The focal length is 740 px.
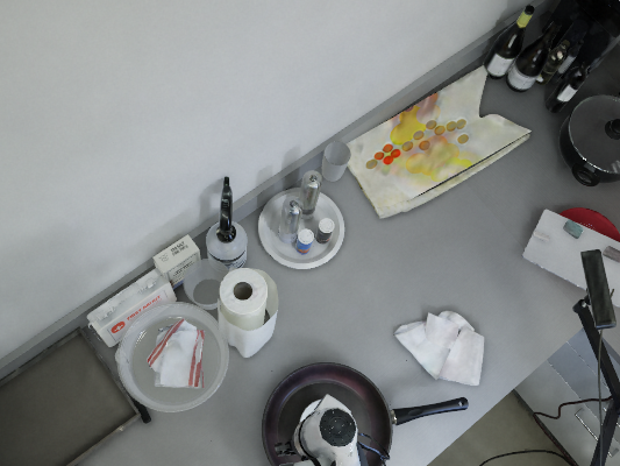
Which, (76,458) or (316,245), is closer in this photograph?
(76,458)

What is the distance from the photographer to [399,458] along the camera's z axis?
178.9cm

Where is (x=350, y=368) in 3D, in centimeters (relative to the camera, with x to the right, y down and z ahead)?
(9.9, 33.1, 179.5)

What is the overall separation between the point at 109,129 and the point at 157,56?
15.8cm

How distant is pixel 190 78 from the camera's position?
1225mm

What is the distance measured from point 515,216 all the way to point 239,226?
786mm

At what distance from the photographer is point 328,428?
1.321m

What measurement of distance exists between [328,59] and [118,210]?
1.741ft

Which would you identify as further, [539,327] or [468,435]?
[468,435]

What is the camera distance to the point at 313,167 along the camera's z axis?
200.7 centimetres

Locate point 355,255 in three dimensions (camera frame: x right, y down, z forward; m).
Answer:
(0.121, 0.060, 1.958)

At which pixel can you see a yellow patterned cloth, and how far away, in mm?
(460,134), 2100 mm

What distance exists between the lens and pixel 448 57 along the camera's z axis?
2079mm

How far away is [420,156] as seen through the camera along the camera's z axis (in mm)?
2065

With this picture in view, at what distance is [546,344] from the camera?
6.313 feet

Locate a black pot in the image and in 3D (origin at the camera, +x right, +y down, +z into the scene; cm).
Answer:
[583,171], at (74.1, -16.6, 198.7)

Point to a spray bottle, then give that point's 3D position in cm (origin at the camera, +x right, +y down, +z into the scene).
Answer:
[228, 235], at (-19.3, 0.7, 174.3)

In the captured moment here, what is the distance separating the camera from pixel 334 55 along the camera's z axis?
1539mm

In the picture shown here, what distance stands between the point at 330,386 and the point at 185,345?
14.71 inches

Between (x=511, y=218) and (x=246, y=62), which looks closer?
(x=246, y=62)
